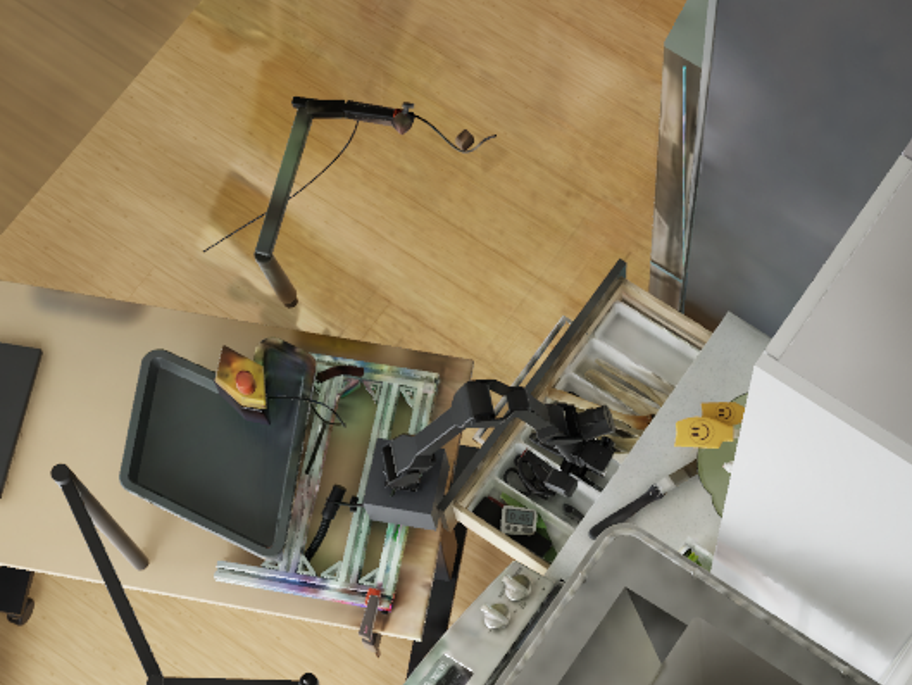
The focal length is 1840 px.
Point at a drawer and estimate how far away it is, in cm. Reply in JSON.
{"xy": [666, 316], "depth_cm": 391.7}
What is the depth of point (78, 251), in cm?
488.2
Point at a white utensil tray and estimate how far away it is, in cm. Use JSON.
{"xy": [630, 345], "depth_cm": 394.7}
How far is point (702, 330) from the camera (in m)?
3.864
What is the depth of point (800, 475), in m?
2.311
